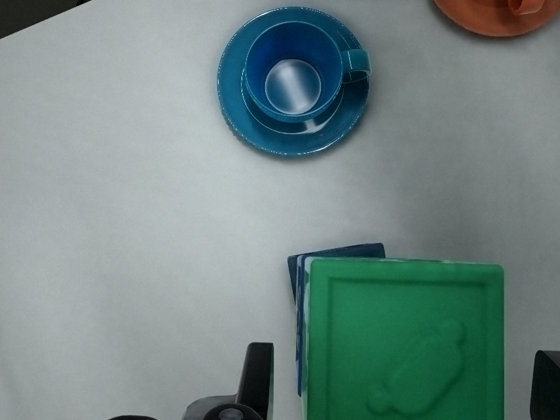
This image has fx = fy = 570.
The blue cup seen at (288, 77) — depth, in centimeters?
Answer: 36.8 cm.
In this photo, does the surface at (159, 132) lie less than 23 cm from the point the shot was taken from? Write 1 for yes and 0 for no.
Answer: 0
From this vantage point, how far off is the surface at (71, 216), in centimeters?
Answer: It's 37.0 cm away.
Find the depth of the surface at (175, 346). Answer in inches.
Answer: Somewhere near 14.3 in.
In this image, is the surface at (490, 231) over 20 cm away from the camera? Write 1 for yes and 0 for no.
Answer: 1
